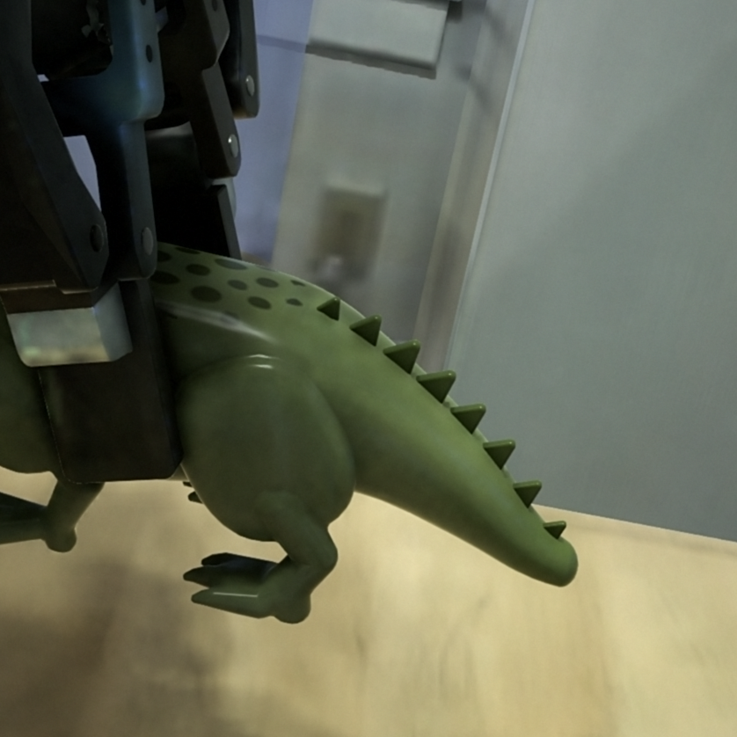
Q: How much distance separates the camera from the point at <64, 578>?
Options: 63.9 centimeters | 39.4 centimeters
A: 39.4 centimeters
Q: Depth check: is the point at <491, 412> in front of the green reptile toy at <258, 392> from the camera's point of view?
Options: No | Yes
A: No
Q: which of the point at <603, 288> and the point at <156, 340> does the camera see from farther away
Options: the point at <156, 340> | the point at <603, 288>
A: the point at <603, 288>
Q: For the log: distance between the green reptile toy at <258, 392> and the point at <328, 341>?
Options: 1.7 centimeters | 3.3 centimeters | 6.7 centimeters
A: 1.7 centimeters
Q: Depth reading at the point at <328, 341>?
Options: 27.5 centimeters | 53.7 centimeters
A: 27.5 centimeters
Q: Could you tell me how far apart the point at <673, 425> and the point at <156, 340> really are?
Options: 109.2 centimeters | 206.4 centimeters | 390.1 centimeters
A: 109.2 centimeters
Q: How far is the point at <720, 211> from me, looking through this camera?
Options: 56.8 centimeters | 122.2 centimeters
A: 122.2 centimeters
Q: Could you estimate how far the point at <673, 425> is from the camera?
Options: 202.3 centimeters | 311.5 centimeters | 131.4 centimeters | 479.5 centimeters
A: 131.4 centimeters
